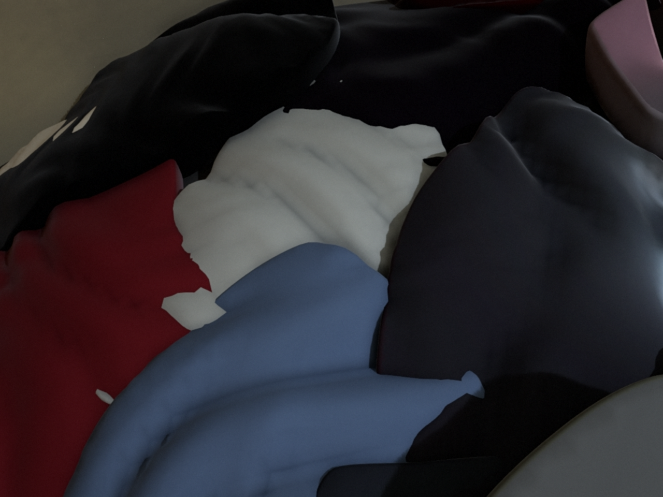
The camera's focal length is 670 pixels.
(1) I'd like the distance from the camera to the garment seen at (224, 90). I need it in inches. A rough figure will do. Number only.
Solution: 14
(2) Does the point at (597, 115) lie farther from the camera than the point at (601, 381)? Yes or no?
Solution: Yes
(3) Estimate how far the point at (593, 138) lies from the garment seen at (224, 90) in the physical scene. I need it in inches. A rough figure will do. Number only.
Solution: 7
(4) Does the point at (521, 56) lie farther from the camera than the point at (428, 376)? Yes or no?
Solution: Yes
(5) Is the point at (573, 482) nearer the camera than the point at (593, 138), or is it the reverse?
Solution: point at (573, 482)
(6) From the camera, how far is the point at (188, 194) in inches? A rough figure will do. Number only.
Solution: 13
(7) The point at (188, 194) is how far from the point at (428, 376) in inches? A rough figure will do. Number only.
Solution: 6
(8) How far does the point at (573, 482) sit from the point at (521, 56) in inches? A rough figure will do. Number only.
Solution: 10
